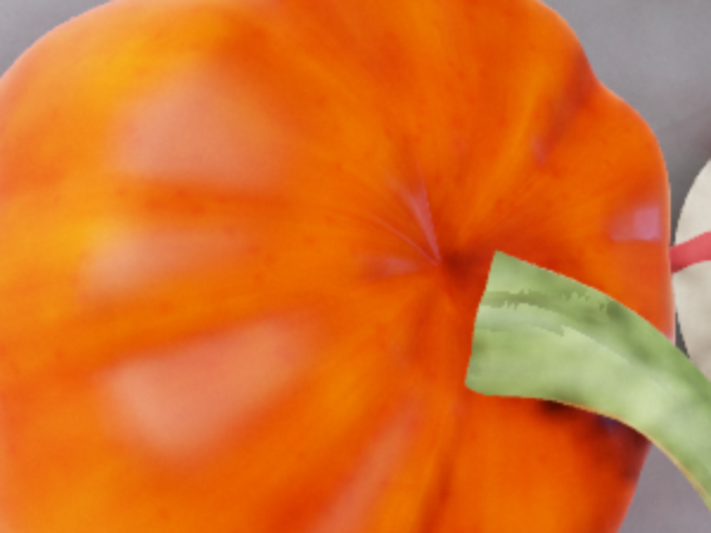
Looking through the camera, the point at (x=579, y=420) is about ten centimetres away.
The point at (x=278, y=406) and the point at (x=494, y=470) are two centimetres apart.
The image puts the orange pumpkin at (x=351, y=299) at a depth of nine centimetres.
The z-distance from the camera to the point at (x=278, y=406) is nine centimetres.
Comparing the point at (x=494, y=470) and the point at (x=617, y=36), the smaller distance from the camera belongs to the point at (x=494, y=470).
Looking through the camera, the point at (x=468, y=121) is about ten centimetres away.
